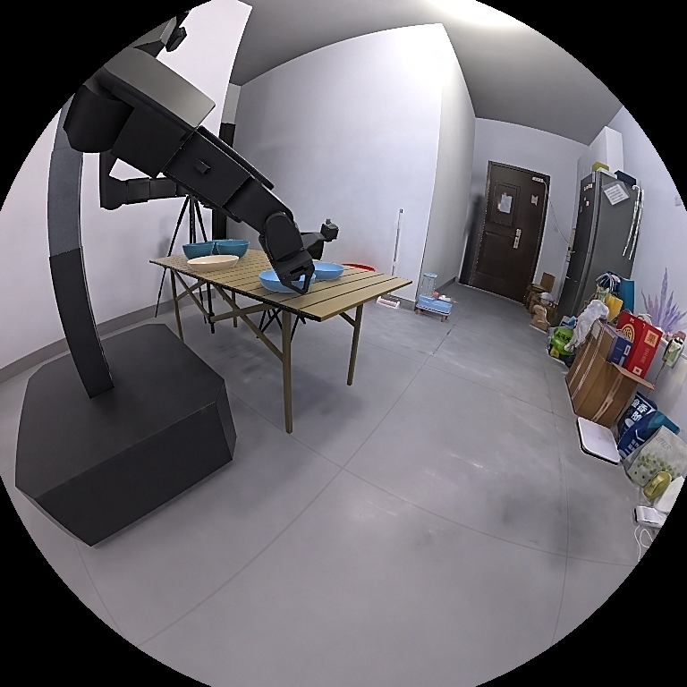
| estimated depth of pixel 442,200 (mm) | 1818 |
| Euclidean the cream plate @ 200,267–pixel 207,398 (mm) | 429 |
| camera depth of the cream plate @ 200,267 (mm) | 678 |
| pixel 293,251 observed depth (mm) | 411 |
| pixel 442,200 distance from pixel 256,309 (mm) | 1962 |
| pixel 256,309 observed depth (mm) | 627 |
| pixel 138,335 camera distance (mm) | 695 |
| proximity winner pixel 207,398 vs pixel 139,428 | pixel 139,428 |
